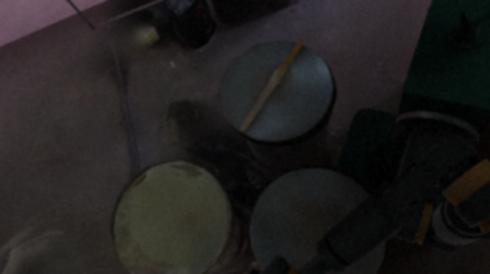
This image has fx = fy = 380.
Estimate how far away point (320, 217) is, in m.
1.157
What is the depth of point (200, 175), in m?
1.307
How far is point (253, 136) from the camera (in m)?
1.310
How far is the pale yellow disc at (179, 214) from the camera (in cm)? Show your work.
Real span ≈ 33.7 cm
Endpoints: (155, 261), (203, 169)
Span in the image = √((203 - 155)² + (261 - 169)²) = 104 px
Depth = focal length · real span / span in the image = 380 · 33.7 / 104 = 123.1 cm
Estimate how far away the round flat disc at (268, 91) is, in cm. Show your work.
Real span ≈ 40.7 cm
Endpoints: (218, 91), (333, 91)
Span in the image = 333 - 218 = 115 px
Depth = focal length · real span / span in the image = 380 · 40.7 / 115 = 134.5 cm
